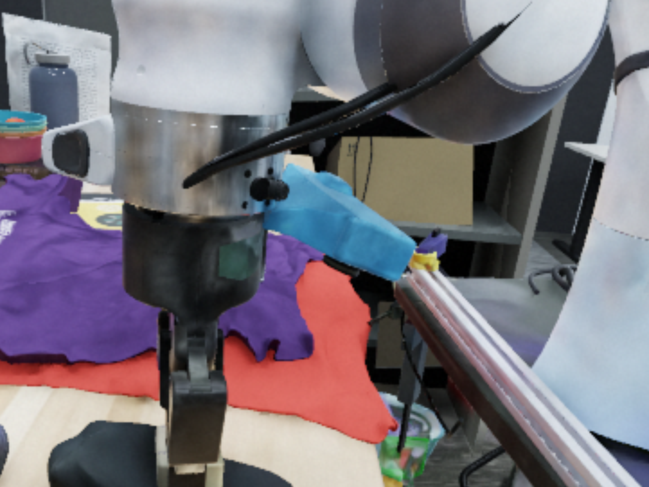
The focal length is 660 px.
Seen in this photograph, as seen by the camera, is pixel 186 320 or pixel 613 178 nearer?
pixel 186 320

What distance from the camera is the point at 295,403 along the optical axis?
531 mm

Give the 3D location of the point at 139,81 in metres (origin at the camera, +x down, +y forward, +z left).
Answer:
(-0.071, 0.291, 0.082)

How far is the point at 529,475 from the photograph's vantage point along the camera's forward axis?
466 millimetres

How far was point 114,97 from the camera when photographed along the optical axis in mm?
304

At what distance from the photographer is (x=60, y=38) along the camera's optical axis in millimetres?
1259

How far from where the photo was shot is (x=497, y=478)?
2.145 m

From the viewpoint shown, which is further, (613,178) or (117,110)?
(613,178)

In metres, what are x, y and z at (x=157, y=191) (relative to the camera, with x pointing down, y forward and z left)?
(-0.024, 0.299, 0.077)

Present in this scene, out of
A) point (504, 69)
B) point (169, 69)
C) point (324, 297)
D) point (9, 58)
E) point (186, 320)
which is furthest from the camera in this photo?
point (9, 58)

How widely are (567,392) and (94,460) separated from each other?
342 mm

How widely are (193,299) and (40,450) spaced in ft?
0.709

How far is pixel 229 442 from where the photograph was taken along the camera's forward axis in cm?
47.7

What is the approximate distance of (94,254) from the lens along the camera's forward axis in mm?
757

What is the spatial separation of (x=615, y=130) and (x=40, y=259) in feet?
1.842

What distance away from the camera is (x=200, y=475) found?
14.44 inches

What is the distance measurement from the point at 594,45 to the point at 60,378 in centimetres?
45.5
